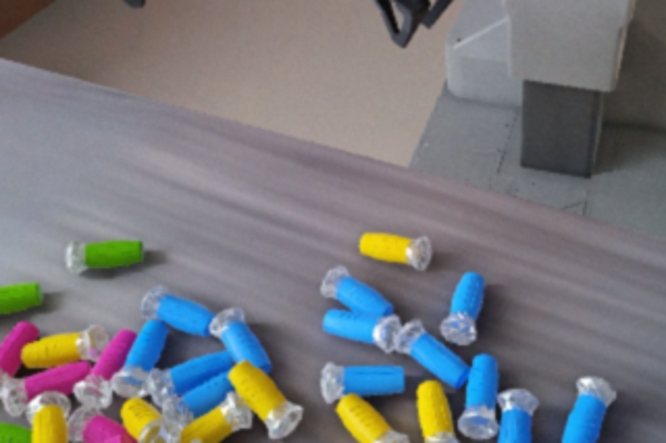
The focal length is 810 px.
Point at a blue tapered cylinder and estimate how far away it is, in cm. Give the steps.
Pixel: (390, 379)
Edge pixels: (321, 382), (403, 382)
Size in the image = 403 - 321 = 82 px
Physical size ≈ 5.5 cm
Depth = focal length * physical size / size in the image = 810 * 5.5 / 82 = 54.3 cm
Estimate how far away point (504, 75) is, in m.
1.468
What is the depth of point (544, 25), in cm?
116.5
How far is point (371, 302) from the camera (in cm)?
58.7
